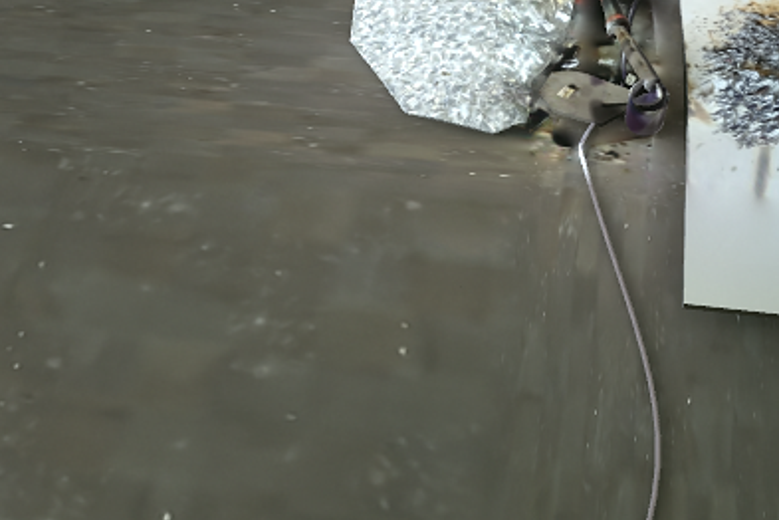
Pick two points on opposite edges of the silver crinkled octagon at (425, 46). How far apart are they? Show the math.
Real size ≈ 26.4 cm
Opposite edges: (353, 44), (556, 51)
Apparent size = √((556 - 353)² + (51 - 44)²) = 203 px
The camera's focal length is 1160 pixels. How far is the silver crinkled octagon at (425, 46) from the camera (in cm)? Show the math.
Depth = focal length · real size / apparent size = 1160 · 26.4 / 203 = 150.9 cm
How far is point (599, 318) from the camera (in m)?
1.23
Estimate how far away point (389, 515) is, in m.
1.12
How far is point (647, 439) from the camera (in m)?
1.13
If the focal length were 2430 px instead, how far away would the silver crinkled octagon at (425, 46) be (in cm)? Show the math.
Depth = focal length · real size / apparent size = 2430 · 26.4 / 203 = 316.0 cm
